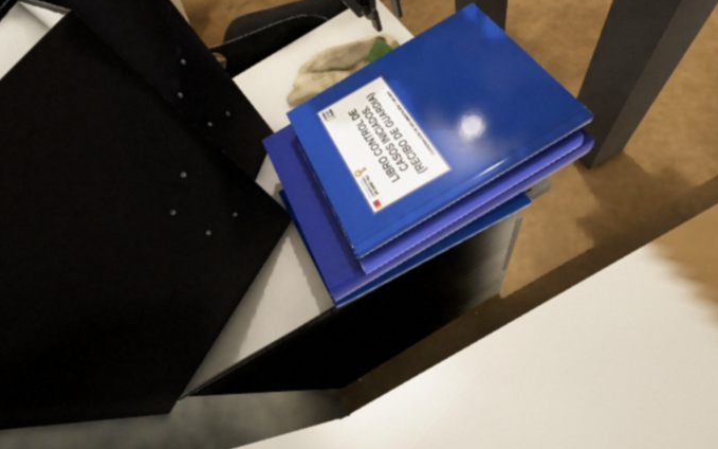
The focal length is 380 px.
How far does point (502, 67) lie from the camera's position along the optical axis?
43.1 cm

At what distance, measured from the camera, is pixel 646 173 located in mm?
1116

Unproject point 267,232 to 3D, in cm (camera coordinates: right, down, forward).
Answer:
(-12.4, 1.0, 51.6)

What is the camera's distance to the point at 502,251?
71.2 centimetres

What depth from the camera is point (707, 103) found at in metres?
1.14

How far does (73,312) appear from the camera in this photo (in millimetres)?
336

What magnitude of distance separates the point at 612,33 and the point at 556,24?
73.3 centimetres

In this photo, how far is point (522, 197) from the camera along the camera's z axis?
45.2cm

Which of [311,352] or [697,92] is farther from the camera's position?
[697,92]

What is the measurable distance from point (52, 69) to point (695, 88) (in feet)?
5.34

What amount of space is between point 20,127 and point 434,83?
1.261ft

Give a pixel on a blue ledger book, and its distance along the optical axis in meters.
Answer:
(336, 273), 0.426 meters

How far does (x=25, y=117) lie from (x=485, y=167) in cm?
37.8

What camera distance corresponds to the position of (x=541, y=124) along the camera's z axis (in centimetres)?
39.0

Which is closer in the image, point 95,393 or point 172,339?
point 95,393

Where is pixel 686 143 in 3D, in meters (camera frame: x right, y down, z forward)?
(1.015, -0.250, 1.116)

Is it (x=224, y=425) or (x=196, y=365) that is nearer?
(x=196, y=365)

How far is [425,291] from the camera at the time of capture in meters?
0.68
